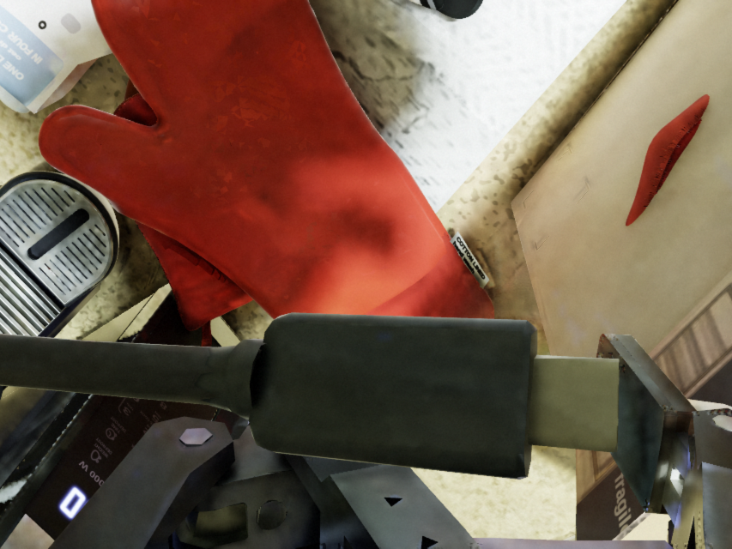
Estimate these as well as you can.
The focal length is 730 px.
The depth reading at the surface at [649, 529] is twenty-nine centimetres.
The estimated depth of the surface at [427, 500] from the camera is nine centimetres.
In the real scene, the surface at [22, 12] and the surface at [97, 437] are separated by twenty-six centimetres, point to point.
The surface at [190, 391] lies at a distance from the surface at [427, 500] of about four centimetres.
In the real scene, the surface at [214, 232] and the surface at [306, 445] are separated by forty-two centimetres, point to point.
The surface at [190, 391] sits eight centimetres from the camera.
